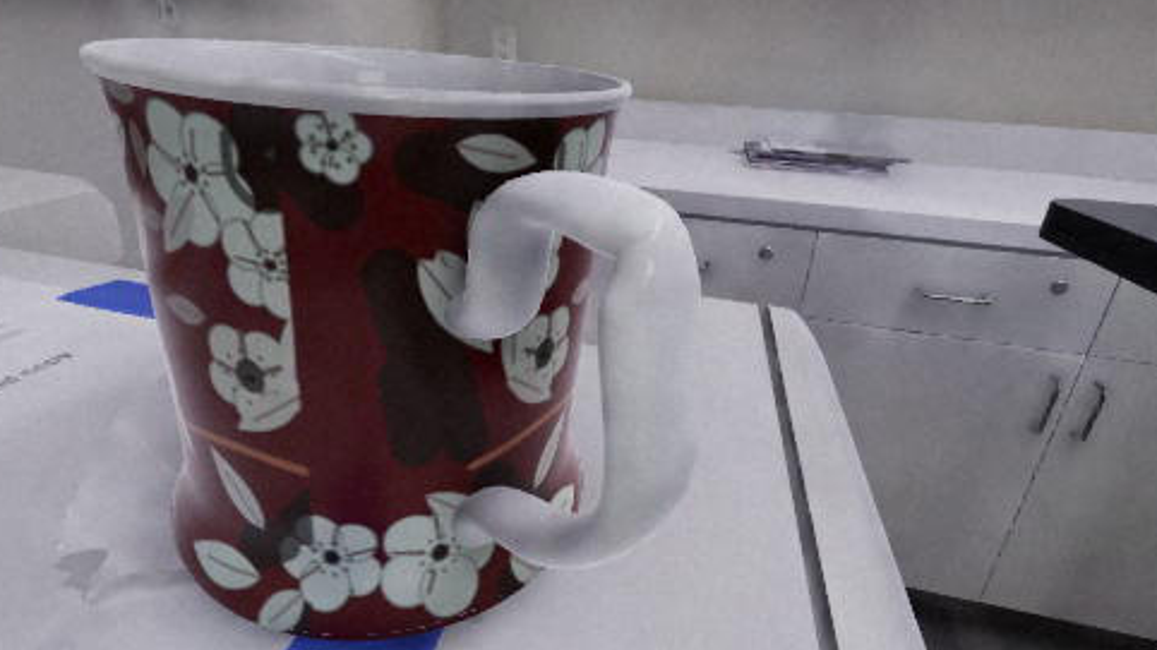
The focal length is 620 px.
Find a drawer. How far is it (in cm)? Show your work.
Location: (860, 267)
Edge pixels: (953, 335), (965, 247)
Span in pixels = √((965 − 953)² + (335 − 247)²) = 89 px
Real span ≈ 15.6 cm
Distance = focal length × real span ÷ span in pixels = 620 × 15.6 ÷ 89 = 108.7 cm
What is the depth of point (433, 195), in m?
0.082
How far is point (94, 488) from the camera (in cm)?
13.8
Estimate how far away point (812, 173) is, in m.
1.312
